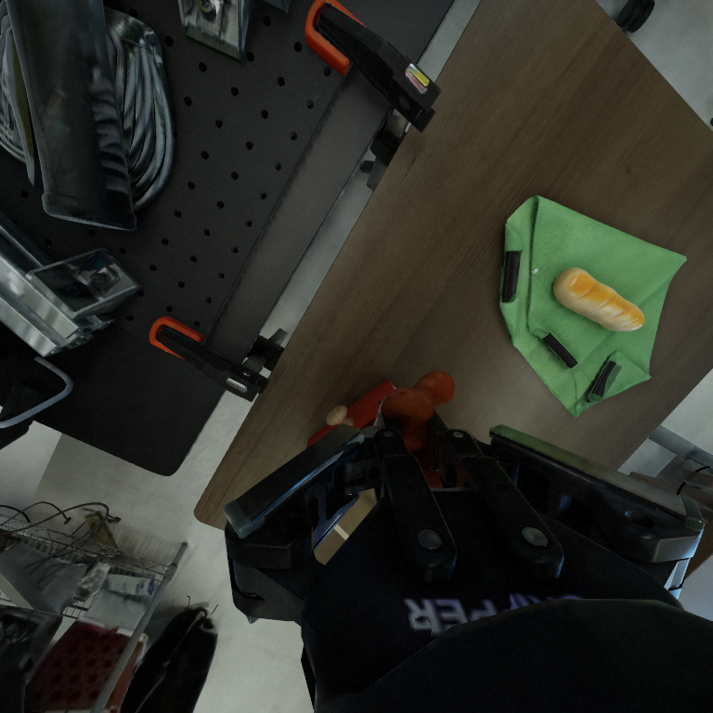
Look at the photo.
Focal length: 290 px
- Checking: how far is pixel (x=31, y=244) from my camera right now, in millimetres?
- 229 mm.
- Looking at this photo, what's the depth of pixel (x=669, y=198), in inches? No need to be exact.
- 11 in.
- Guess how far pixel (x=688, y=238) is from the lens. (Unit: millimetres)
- 299 mm.
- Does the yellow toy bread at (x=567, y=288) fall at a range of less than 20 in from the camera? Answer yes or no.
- Yes.
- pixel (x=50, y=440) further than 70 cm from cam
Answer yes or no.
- Yes.
